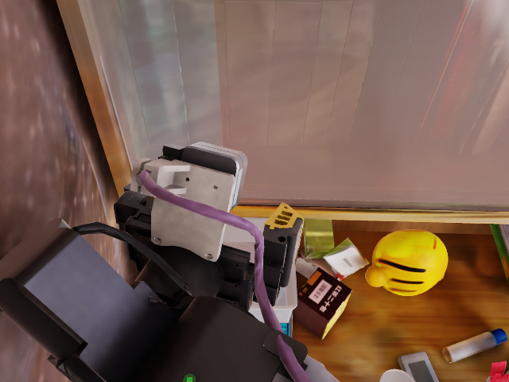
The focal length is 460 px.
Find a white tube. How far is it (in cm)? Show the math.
Position in the image: (472, 347)
Edges: (443, 356), (495, 337)
Apparent size = √((495 - 443)² + (356 - 337)²) = 55 px
Actual size ≈ 10.5 cm
Depth = focal length · actual size / apparent size = 460 · 10.5 / 55 = 87.8 cm
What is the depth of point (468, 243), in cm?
102.9
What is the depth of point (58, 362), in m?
0.258
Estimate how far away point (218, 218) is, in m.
0.233
